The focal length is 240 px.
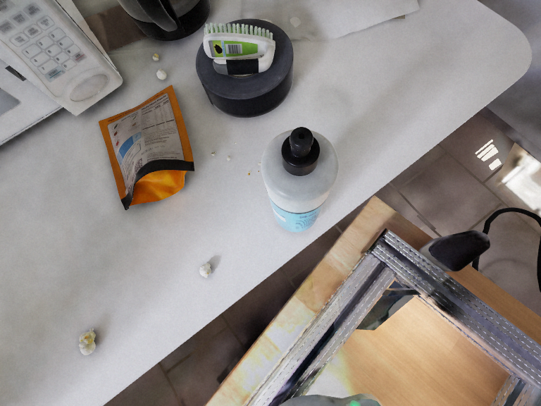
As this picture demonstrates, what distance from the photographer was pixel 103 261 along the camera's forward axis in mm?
361

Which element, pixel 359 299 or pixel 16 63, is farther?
pixel 16 63

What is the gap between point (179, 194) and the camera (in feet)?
1.246

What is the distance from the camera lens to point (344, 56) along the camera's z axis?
0.424 m

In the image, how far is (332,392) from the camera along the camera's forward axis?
293 mm

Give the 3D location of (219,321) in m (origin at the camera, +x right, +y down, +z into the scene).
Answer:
(-0.214, 0.498, 1.026)

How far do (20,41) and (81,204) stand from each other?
22.0cm

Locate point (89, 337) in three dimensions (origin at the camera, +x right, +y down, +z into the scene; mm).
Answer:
(-238, 176, 321)

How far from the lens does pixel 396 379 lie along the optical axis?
0.291 metres

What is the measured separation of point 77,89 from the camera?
1.259 ft

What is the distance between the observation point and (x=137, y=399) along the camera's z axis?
0.974 m

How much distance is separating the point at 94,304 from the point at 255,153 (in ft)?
1.048

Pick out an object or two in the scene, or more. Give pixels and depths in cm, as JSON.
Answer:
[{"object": "orange packet", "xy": [146, 160], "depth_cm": 33.1}]

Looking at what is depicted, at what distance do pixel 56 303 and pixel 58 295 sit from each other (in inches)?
0.41

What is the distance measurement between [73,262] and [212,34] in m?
0.390

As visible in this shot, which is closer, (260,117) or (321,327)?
(321,327)

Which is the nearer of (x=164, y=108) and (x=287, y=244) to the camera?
(x=287, y=244)

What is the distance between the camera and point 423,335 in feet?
0.988
